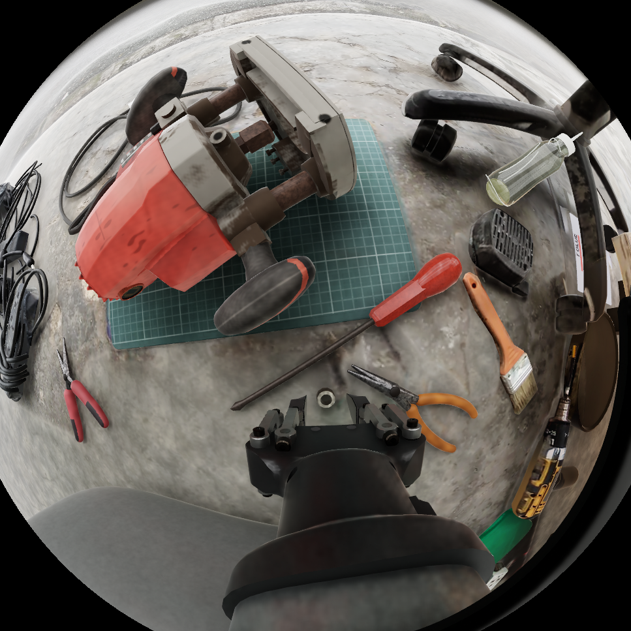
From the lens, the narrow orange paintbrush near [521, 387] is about 22.8 centimetres away.
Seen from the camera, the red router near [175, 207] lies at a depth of 14.5 centimetres.
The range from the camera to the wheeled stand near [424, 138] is 22.9 centimetres.
